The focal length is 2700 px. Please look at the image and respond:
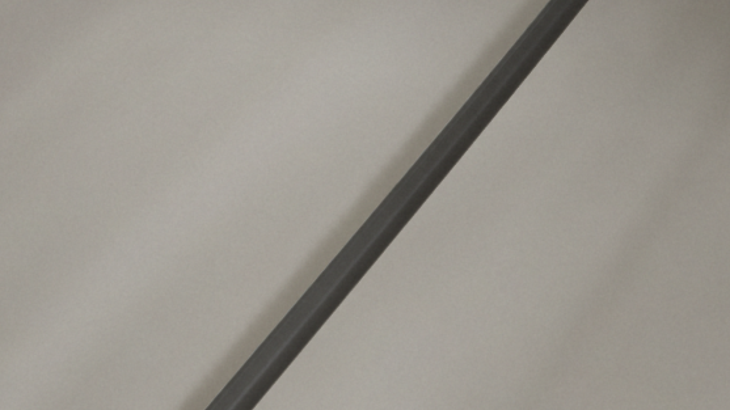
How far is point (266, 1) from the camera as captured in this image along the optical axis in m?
0.646

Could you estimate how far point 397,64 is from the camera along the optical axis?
61.6 cm

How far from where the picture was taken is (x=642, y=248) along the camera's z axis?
0.546 meters

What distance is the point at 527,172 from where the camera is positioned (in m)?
0.573

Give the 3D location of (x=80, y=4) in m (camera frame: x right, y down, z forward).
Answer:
(-0.069, -0.049, 0.656)

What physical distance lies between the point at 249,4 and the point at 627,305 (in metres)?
0.156

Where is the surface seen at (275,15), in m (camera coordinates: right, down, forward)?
(-0.021, -0.045, 0.641)

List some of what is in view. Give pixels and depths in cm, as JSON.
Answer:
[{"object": "glue gun cable", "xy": [433, 157], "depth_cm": 50.7}]

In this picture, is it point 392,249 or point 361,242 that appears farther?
point 392,249

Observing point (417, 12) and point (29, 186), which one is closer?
point (29, 186)

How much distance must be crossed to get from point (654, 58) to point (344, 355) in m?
0.121

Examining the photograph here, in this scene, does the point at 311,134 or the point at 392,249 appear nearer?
the point at 392,249

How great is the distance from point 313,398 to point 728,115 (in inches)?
4.84

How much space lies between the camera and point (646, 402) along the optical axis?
505 millimetres

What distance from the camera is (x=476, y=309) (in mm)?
535

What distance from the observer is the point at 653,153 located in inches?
22.58

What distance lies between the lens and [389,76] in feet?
2.007
